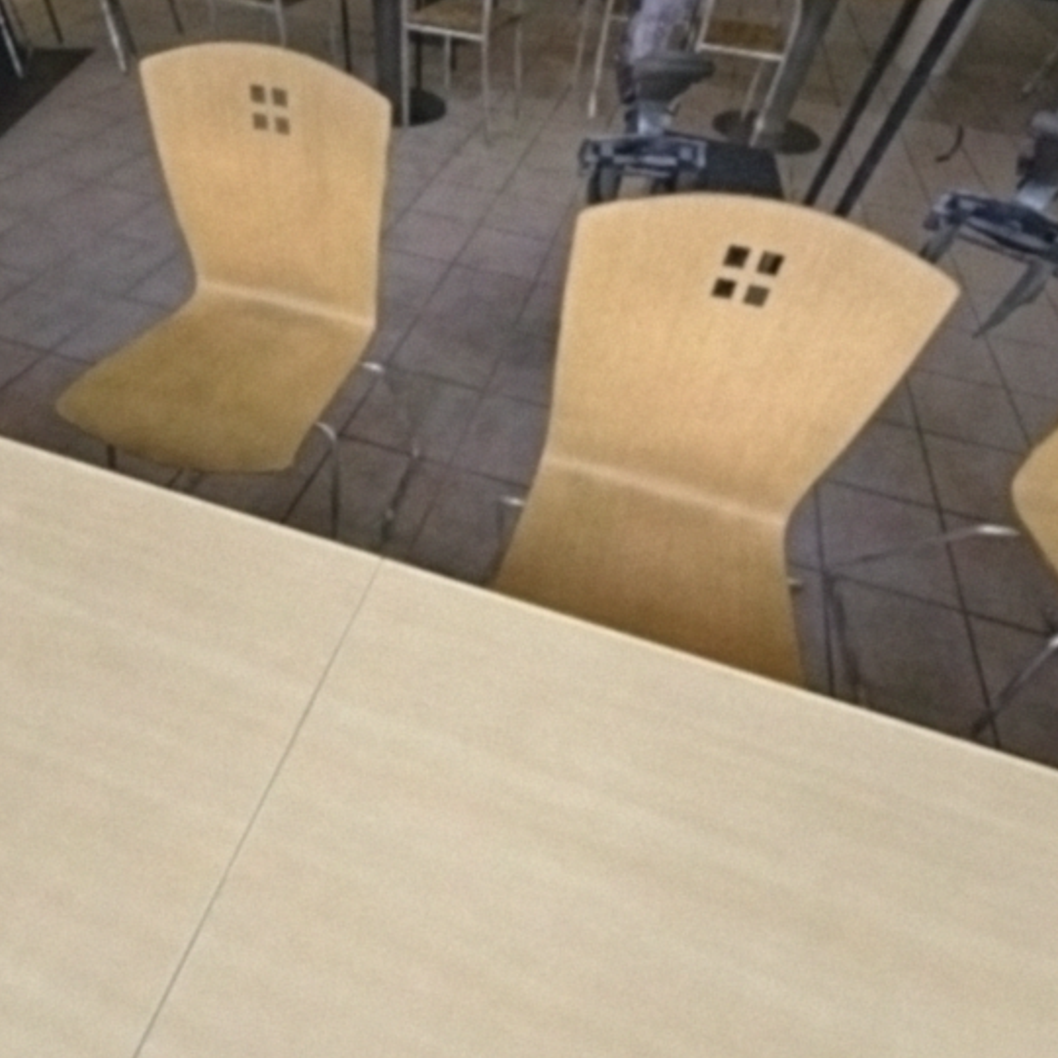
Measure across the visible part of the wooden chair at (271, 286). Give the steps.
True size ≈ 63.7 cm
Edges: (226, 472), (327, 64)
Size in the image = √((327 − 226)² + (472 − 64)²) = 420 px
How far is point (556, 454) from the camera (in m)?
0.922
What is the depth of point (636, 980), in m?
0.303
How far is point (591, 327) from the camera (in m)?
0.783
